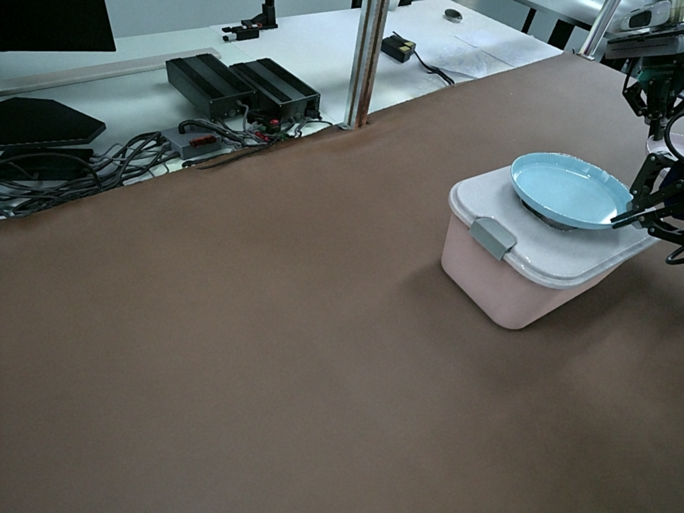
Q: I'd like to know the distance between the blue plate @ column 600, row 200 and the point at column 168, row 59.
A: Approximately 1.122 meters
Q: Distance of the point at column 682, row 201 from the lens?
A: Approximately 0.520 meters
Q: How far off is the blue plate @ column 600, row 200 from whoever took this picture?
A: Approximately 0.677 meters
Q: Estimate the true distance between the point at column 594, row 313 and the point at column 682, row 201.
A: Approximately 0.294 meters
